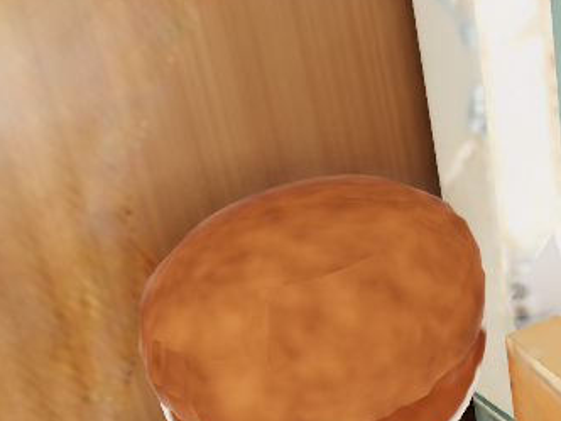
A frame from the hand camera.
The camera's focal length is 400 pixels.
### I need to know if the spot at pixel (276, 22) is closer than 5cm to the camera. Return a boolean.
False

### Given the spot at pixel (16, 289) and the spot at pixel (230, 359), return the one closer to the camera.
The spot at pixel (230, 359).

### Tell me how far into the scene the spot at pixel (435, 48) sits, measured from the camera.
8.5cm.

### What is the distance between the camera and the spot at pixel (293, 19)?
8.7cm.

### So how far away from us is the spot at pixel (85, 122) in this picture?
7.8cm.

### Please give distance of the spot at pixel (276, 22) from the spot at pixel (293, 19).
0.4cm.

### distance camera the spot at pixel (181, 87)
8.2cm.

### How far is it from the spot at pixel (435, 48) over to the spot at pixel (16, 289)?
9.7cm.

